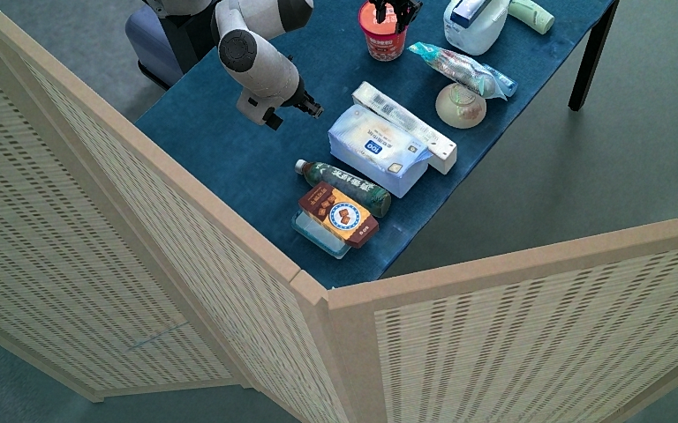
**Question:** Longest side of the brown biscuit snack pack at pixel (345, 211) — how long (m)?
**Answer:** Approximately 0.16 m.

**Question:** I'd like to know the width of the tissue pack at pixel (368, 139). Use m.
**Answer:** Somewhere near 0.13 m.

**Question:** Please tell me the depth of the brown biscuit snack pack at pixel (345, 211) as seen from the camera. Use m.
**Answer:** About 1.62 m.

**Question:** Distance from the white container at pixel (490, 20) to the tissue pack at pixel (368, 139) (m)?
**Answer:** Around 0.40 m.

